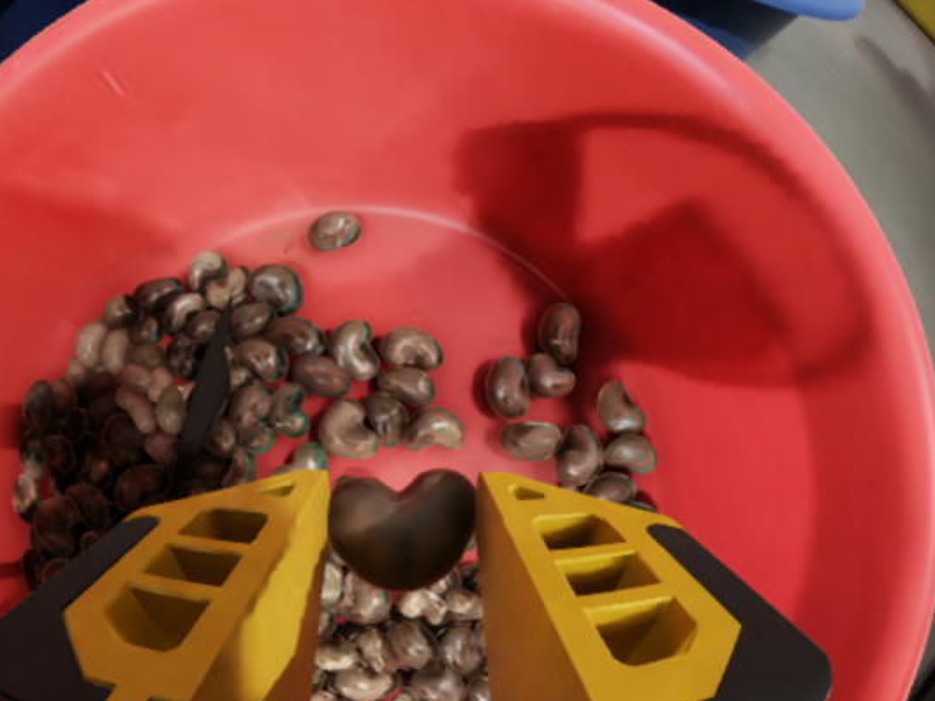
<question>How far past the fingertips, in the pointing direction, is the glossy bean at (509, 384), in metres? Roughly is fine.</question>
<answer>0.14 m from the fingertips.</answer>
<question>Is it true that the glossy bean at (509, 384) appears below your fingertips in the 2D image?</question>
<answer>No.</answer>
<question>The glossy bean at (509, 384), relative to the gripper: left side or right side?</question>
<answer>Right, no doubt.</answer>
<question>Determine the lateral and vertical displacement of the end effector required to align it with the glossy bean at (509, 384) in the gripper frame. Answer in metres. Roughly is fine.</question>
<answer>Go 0.05 m right and 0.07 m down.</answer>
